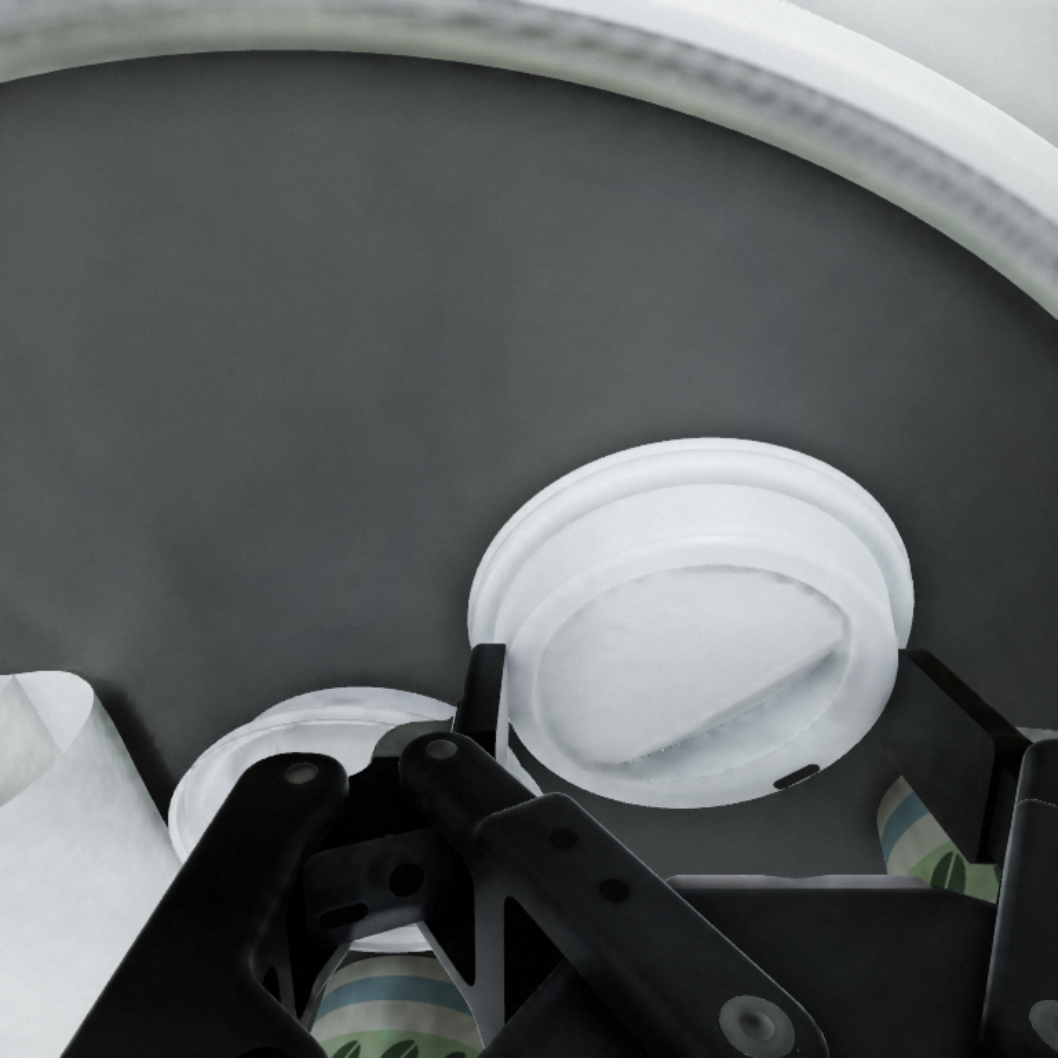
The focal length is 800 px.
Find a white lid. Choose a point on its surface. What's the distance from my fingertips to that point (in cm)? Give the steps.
Where the fingertips would meet: at (685, 671), depth ≈ 16.7 cm
White lid: at (700, 667), depth ≈ 15.4 cm
Forward = object depth - fingertip depth = 15.4 - 16.7 = -1.3 cm
Right of the fingertips ≈ 0.0 cm
Down from the fingertips ≈ -0.3 cm
Straight-line distance = sqrt(forward^2 + right^2 + down^2) = sqrt((-1.3)^2 + 0.0^2 + (-0.3)^2) = 1.3 cm
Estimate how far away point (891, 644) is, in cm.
14.6
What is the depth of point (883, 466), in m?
0.15
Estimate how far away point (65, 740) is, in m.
0.19
